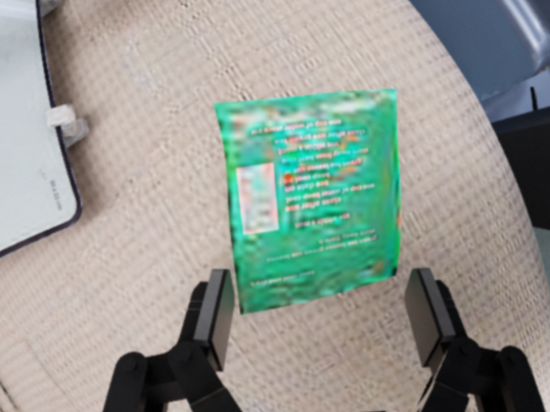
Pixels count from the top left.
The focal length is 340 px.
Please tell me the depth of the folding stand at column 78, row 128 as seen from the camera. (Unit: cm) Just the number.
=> 21.8
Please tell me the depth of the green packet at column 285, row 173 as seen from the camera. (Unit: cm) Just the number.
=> 13.8
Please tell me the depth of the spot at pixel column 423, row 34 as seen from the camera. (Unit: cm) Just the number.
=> 21.3
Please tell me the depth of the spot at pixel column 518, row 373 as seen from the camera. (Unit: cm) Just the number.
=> 8.0
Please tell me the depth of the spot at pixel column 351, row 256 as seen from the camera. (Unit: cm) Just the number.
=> 15.1
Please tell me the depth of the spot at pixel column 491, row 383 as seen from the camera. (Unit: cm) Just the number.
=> 8.8
